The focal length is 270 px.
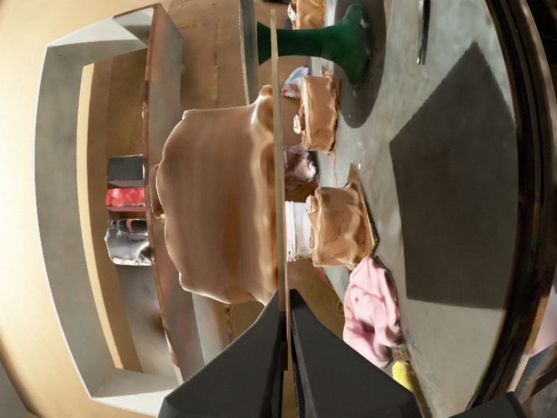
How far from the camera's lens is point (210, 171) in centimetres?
11.7

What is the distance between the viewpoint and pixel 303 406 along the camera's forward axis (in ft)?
0.25

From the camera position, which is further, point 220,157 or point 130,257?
point 130,257

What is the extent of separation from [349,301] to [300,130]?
0.42 meters

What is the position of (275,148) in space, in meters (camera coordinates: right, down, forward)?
(-0.001, -0.022, 0.096)

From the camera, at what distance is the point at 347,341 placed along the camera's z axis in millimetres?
314

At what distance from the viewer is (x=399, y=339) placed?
25.1 centimetres

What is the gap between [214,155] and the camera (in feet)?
0.39

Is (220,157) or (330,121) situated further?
(330,121)

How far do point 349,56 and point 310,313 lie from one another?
1.217 feet

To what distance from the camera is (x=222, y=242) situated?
118mm

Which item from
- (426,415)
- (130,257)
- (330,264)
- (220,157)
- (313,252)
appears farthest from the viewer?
(130,257)

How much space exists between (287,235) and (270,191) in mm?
592

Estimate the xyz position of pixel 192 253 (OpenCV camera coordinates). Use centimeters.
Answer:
(-4.2, 2.2, 12.3)

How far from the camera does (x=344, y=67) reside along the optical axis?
1.189 ft

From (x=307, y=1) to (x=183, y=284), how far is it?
0.69 m

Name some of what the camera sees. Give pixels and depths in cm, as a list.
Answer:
- cake stand (340,46): 32.9 cm
- red container (119,200): 70.7 cm
- pink cloth (369,305): 30.6 cm
- chocolate cake (213,226): 11.6 cm

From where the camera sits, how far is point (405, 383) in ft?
0.67
